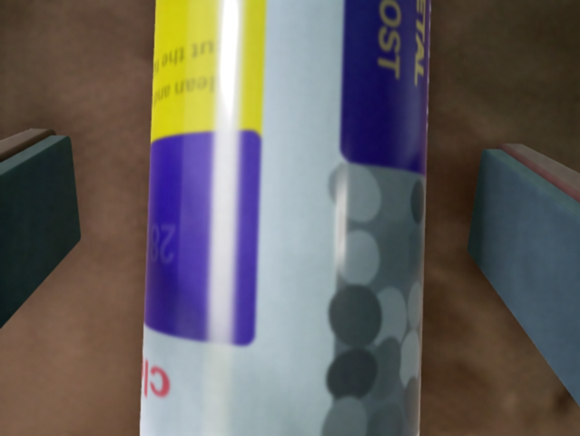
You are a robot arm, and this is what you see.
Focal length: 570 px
pixel <252, 44> z-depth	7.8 cm
measured distance pixel <173, 384> to pixel <191, 164>	3.2 cm
Euclidean distance pixel <216, 356> to pixel <323, 401>	1.6 cm
pixel <173, 384> z distance from camera	8.2 cm
camera depth of pixel <323, 401>	7.7 cm
